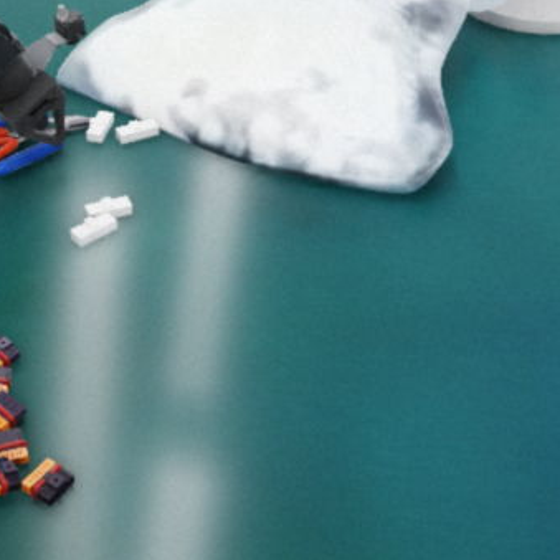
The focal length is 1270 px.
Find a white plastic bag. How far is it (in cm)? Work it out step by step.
Pixel: (298, 58)
Opposite edges: (109, 19), (440, 66)
Span in pixels = √((440 − 109)² + (66 − 19)²) = 334 px
Actual span ≈ 41.4 cm
Depth = focal length × actual span / span in pixels = 1270 × 41.4 / 334 = 157.4 cm
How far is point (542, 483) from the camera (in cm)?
105.3
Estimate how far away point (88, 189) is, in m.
1.396
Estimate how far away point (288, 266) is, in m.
1.283
